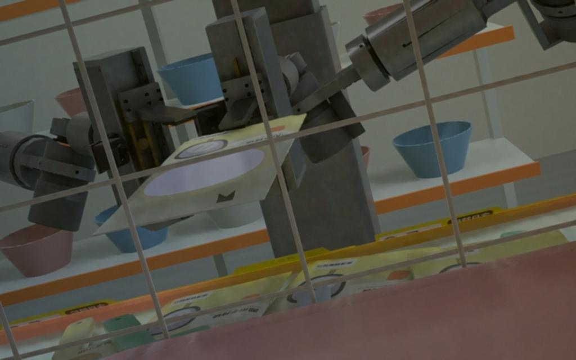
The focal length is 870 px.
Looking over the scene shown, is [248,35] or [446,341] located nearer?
[446,341]

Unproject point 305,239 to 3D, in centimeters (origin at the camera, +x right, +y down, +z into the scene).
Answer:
(2.5, 8.6, 125.1)

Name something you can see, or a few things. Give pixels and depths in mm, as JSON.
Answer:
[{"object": "wire mesh panel", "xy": [114, 170], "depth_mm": 351}]

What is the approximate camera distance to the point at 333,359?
1.123ft

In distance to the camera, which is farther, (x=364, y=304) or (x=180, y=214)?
(x=180, y=214)

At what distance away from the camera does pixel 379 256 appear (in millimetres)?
638

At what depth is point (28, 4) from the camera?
2162mm

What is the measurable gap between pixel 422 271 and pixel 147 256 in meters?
1.88

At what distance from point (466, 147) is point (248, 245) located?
653mm

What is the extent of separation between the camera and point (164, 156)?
800mm

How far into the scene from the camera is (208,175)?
0.56 metres

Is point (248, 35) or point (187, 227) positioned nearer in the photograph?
point (248, 35)

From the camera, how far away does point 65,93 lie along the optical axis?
96.57 inches

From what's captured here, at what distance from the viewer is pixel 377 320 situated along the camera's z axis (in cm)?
34.1

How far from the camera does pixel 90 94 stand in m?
0.34

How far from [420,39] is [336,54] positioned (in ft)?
1.18

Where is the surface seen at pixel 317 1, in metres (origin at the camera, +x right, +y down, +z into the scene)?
(0.043, -0.258, 1.263)

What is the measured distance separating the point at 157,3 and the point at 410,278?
12.29 inches
